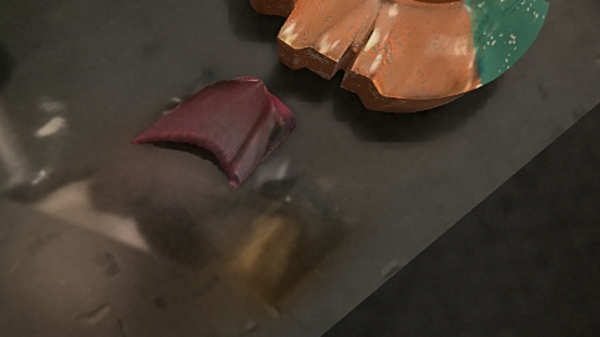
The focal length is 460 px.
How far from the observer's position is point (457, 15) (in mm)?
692

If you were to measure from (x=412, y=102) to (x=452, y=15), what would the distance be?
0.461 ft

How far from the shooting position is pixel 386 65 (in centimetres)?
70.0

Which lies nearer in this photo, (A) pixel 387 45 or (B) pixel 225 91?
(A) pixel 387 45

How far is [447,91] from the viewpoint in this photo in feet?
2.33

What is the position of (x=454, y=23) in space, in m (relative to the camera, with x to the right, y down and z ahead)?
(0.232, -0.218, 0.692)

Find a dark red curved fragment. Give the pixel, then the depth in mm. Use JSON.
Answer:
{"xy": [242, 135], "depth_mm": 752}

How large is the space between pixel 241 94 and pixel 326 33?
6.41 inches

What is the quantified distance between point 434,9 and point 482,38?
0.09m

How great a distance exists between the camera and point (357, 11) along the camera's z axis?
68.8cm

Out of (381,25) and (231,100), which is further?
(231,100)

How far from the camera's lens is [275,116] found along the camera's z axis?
30.46 inches

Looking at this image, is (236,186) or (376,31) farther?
(236,186)

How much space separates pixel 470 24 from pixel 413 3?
0.09 metres

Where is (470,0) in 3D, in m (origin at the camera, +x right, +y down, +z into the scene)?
(0.257, -0.252, 0.694)

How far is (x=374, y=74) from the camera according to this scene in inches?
27.86

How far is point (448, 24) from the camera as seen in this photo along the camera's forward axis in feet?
2.27

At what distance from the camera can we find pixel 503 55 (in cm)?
71.9
